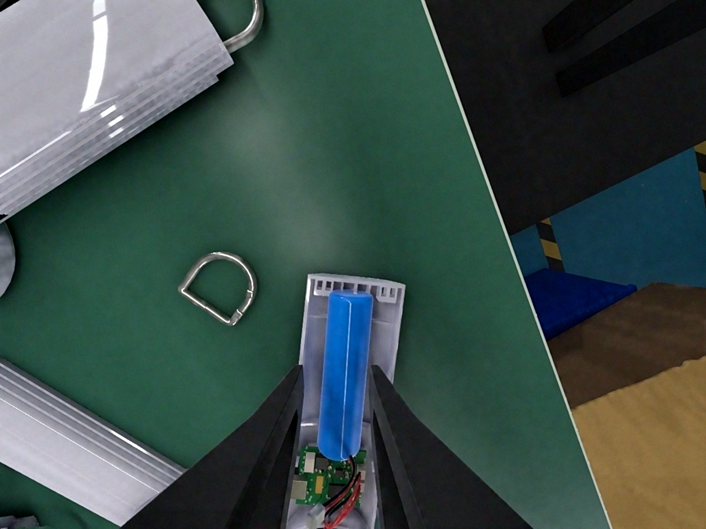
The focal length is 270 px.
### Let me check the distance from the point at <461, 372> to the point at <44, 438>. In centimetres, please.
roughly 19.5 cm

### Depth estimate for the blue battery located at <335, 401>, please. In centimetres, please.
roughly 10.9 cm

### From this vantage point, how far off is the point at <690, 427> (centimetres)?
roughly 29.1 cm

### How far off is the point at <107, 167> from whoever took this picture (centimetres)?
roughly 11.2 cm

